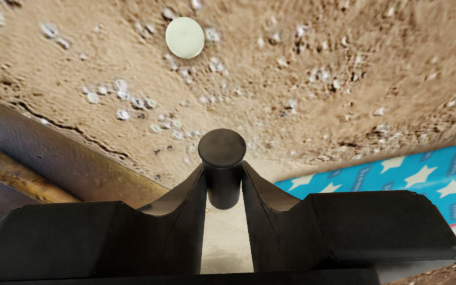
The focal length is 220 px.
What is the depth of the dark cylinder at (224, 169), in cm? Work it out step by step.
True size ≈ 2.2 cm
Opposite edges: (203, 169), (242, 169)
Apparent size = 242 - 203 = 39 px
Distance from the camera = focal length · true size / apparent size = 220 · 2.2 / 39 = 12.4 cm
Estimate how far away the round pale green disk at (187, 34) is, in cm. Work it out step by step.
True size ≈ 3.4 cm
Opposite edges: (171, 51), (198, 24)
Apparent size = √((198 - 171)² + (51 - 24)²) = 38 px
Distance from the camera = focal length · true size / apparent size = 220 · 3.4 / 38 = 19.7 cm
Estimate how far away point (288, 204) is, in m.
0.07
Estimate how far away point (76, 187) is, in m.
0.29
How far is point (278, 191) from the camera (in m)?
0.09
